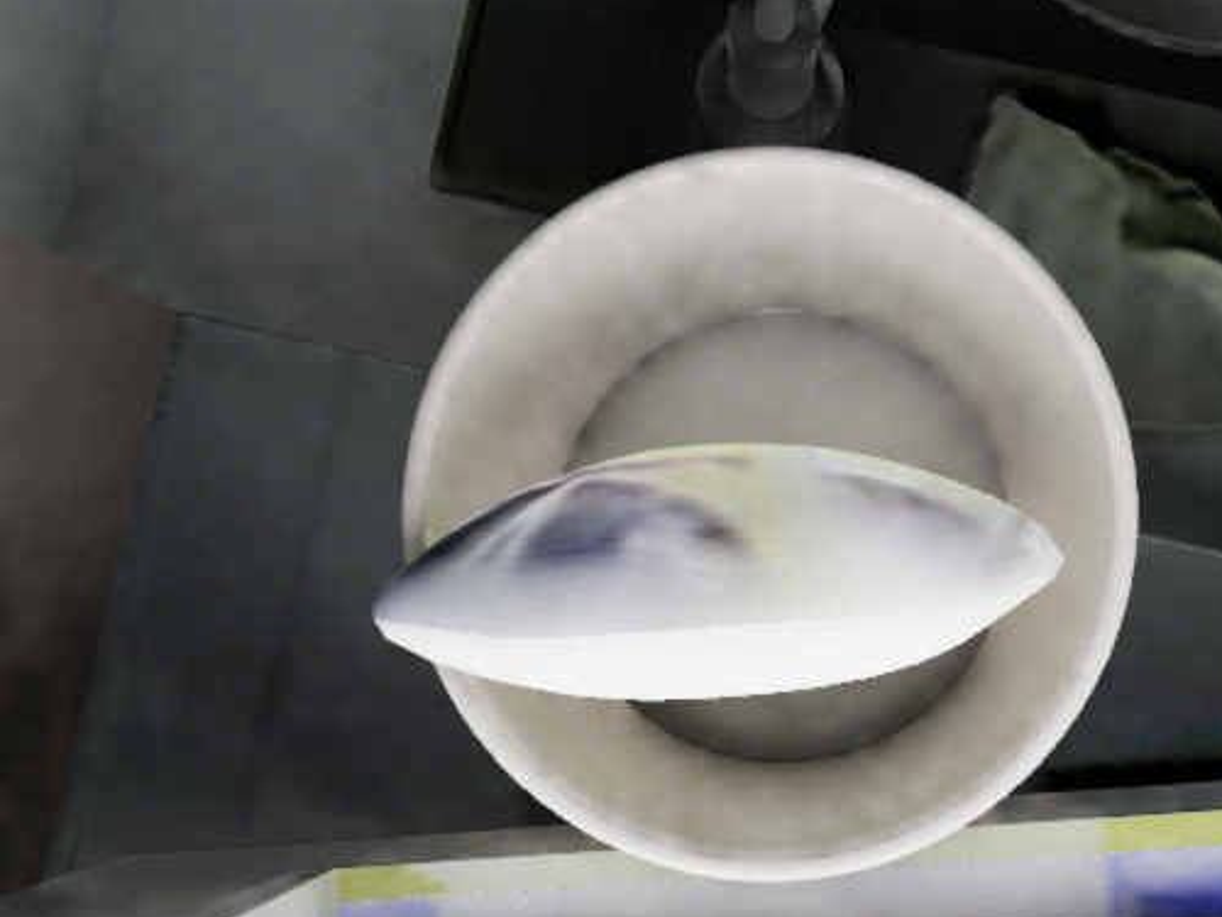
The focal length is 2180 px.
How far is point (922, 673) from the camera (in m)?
0.496
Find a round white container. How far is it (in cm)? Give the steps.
Pixel: (778, 473)
Opposite edges: (510, 254), (1028, 772)
Size in the image = √((1028 − 510)² + (772 − 254)²) = 733 px
Real size ≈ 13.4 cm
Depth = focal length × real size ÷ size in the image = 2180 × 13.4 ÷ 733 = 39.9 cm
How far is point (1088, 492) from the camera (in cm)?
42.1
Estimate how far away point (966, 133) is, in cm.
58.5
